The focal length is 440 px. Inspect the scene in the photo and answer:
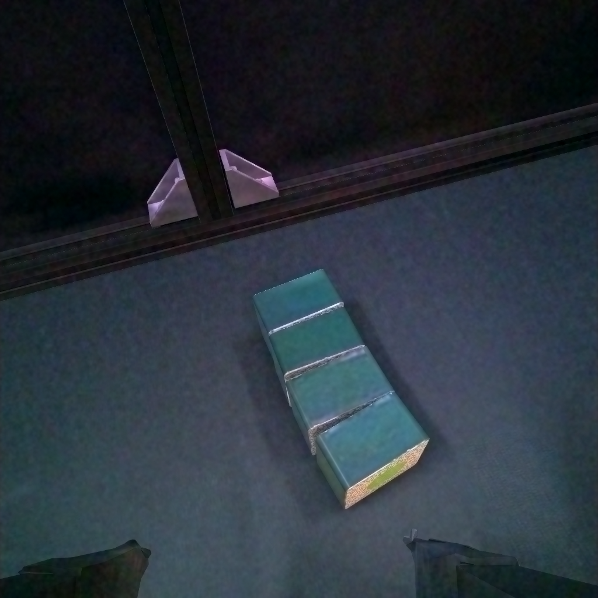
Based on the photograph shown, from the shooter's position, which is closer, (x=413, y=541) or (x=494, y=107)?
(x=413, y=541)

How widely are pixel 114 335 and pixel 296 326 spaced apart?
111 mm

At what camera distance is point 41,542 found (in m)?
0.180

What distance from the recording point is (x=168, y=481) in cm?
19.1

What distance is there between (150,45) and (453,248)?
18.5cm

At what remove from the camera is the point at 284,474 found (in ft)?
0.620

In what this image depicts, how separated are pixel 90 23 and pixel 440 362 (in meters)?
0.217

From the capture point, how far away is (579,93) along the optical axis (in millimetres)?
297

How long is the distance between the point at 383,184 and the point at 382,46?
76 millimetres

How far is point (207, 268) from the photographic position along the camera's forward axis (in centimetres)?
25.9

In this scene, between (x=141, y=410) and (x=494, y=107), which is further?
(x=494, y=107)

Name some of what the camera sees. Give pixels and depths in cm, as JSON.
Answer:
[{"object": "dark green block", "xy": [389, 448], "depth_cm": 15.6}]

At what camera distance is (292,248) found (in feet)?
0.866

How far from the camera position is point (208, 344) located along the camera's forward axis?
9.02 inches

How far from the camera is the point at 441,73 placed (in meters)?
0.250

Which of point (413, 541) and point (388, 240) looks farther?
point (388, 240)

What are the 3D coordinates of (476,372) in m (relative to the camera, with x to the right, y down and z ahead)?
(0.085, 0.036, 0.210)

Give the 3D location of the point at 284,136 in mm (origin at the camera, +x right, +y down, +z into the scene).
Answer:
(-9, -94, 253)
